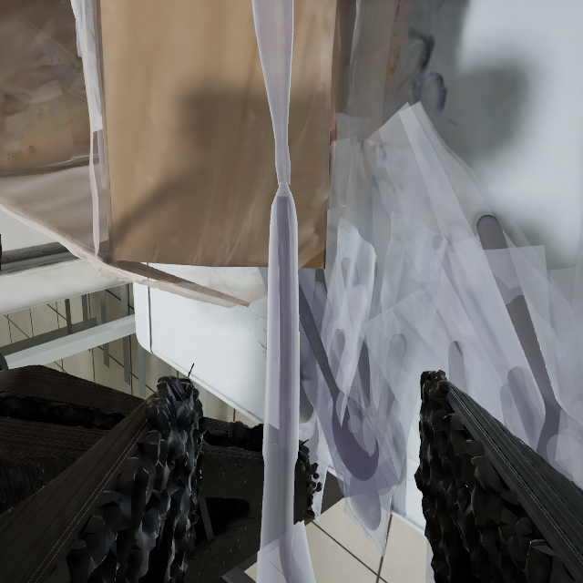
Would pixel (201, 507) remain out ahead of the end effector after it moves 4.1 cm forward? No.
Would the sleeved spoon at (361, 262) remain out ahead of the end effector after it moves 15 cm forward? Yes.
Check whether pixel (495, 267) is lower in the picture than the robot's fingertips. No.
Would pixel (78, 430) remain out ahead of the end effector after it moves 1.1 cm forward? Yes.
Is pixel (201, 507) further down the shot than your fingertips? Yes.
